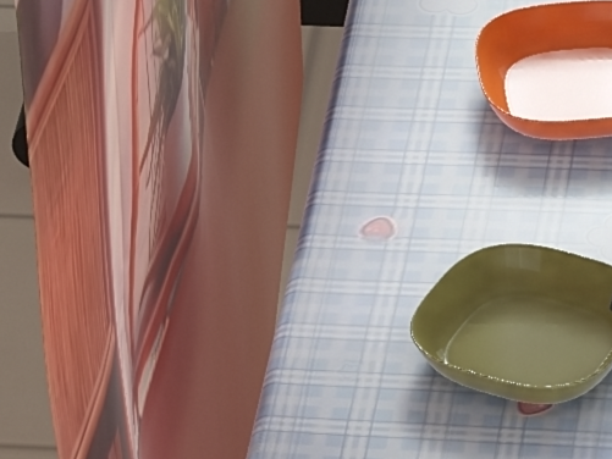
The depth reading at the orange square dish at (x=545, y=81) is 4.43 meters.
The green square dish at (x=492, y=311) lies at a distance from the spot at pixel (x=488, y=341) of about 0.03 meters.
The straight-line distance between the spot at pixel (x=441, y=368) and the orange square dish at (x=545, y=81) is 0.36 meters.
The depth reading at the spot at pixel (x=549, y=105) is 4.41 meters.
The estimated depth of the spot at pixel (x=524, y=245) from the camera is 4.23 meters.
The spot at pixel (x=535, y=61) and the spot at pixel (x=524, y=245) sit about 0.26 meters from each other.
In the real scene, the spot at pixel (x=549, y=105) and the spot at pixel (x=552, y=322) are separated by 0.25 meters, point to point.
